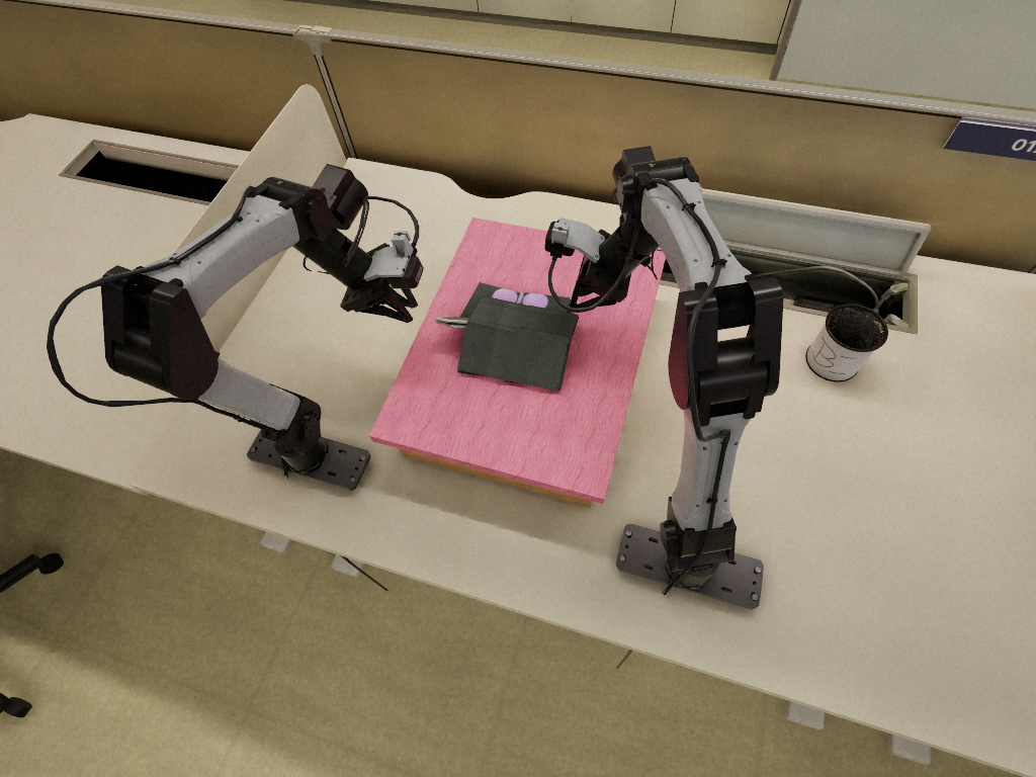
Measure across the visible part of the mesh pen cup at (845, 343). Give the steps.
Actual size ≈ 9.3 cm
Opposite edges: (824, 323), (865, 362)
Size in pixels = √((865 − 824)² + (362 − 323)²) = 57 px
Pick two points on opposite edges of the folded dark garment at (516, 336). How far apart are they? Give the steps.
Actual size ≈ 21.3 cm
Opposite edges: (434, 321), (569, 346)
Size in pixels = √((569 − 434)² + (346 − 321)²) = 137 px
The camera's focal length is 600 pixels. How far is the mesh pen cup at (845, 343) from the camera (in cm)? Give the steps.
Depth = focal length × actual size ÷ size in pixels = 600 × 9.3 ÷ 57 = 97.9 cm
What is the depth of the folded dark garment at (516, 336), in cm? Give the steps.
Depth = focal length × actual size ÷ size in pixels = 600 × 21.3 ÷ 137 = 93.3 cm
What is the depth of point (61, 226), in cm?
139.1
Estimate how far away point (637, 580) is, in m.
0.88
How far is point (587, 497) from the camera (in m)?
0.84
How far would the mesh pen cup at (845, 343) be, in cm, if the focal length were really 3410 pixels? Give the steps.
Depth = focal length × actual size ÷ size in pixels = 3410 × 9.3 ÷ 57 = 556.4 cm
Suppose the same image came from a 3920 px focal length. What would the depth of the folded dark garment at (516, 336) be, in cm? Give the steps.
Depth = focal length × actual size ÷ size in pixels = 3920 × 21.3 ÷ 137 = 609.5 cm
